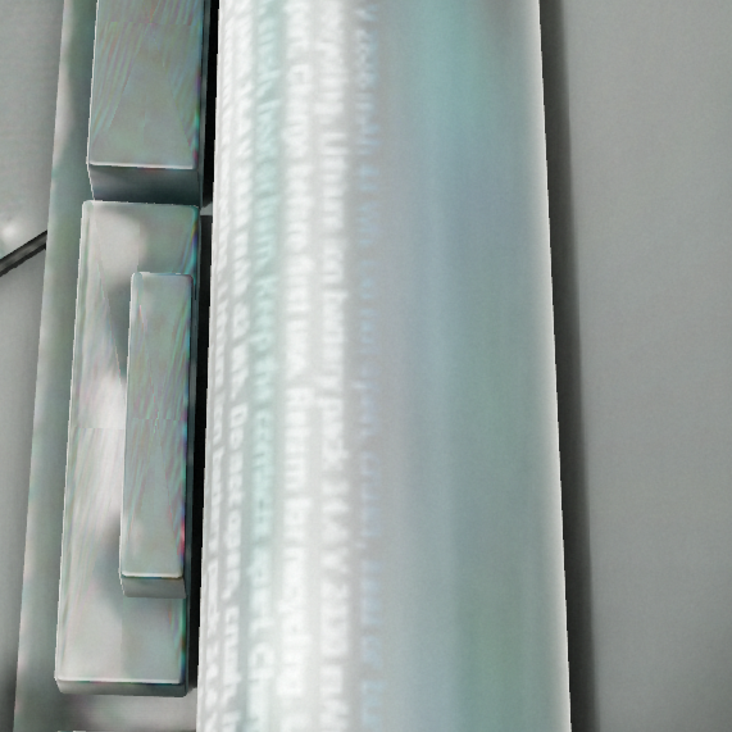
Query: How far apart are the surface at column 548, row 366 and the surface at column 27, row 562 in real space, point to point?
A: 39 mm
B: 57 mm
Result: A
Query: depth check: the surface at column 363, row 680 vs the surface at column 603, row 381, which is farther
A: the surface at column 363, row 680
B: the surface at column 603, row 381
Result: B
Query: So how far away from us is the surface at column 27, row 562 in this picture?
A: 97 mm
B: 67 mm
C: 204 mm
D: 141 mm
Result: D
